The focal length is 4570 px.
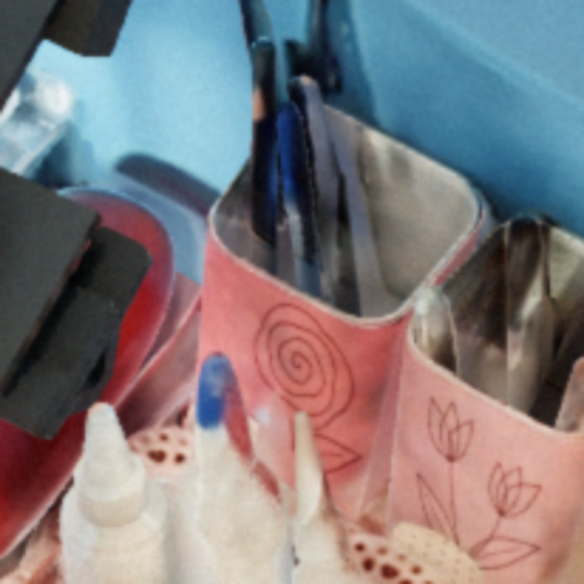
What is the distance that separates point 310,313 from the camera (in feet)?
4.766

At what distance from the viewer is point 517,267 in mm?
1477

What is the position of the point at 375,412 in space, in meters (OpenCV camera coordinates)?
(0.027, 0.039, 1.485)

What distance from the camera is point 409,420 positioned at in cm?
146.2

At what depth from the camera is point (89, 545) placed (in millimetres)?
1428

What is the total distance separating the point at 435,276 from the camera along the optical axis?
1460 millimetres

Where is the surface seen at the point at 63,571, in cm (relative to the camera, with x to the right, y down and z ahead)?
(-7.3, 9.0, 146.4)

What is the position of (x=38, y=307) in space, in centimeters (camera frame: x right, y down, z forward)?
(-7.6, 0.5, 137.5)

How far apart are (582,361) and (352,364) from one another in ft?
0.270

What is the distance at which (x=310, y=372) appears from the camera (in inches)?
58.03

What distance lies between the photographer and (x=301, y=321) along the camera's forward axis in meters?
1.458

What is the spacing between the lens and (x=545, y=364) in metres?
1.515

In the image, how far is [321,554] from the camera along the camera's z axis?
144.2 centimetres
